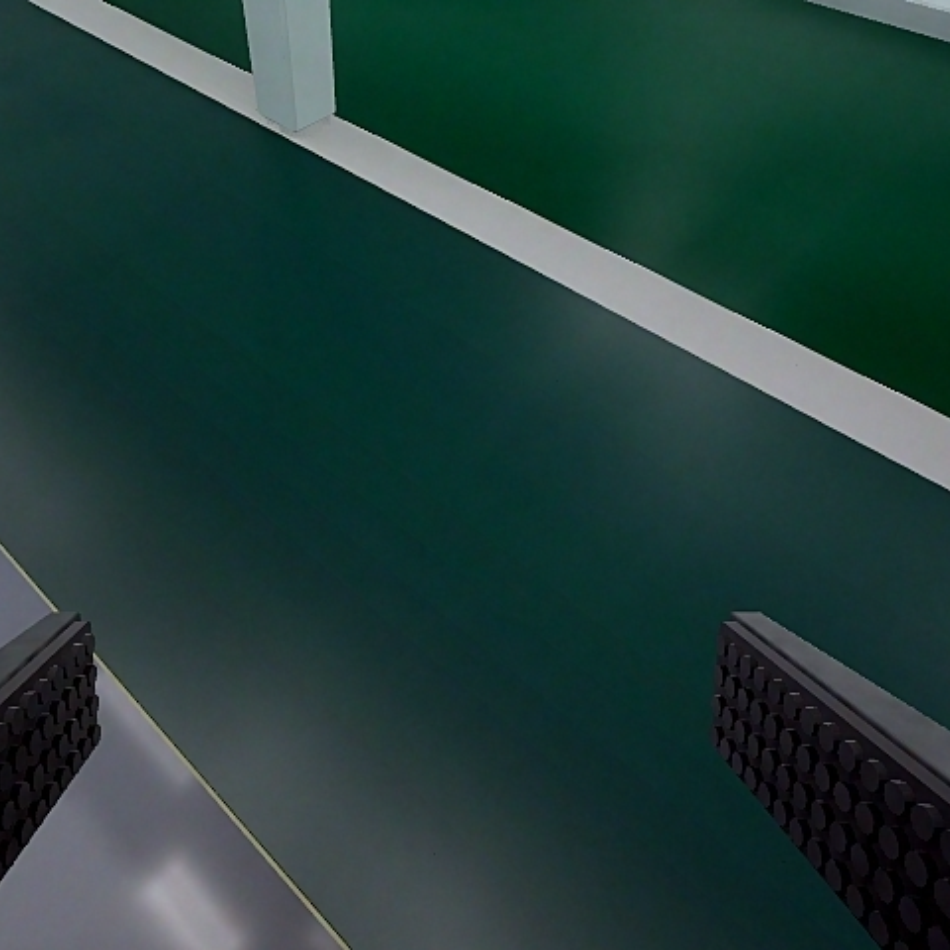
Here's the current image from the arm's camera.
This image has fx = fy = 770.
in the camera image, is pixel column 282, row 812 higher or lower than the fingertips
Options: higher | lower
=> lower
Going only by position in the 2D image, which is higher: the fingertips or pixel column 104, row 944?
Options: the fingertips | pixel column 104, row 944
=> the fingertips
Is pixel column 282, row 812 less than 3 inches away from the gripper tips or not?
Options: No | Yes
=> No
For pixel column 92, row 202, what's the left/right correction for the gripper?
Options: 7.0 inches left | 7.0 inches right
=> 7.0 inches left
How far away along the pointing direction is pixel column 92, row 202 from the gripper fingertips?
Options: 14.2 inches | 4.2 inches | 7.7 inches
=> 14.2 inches
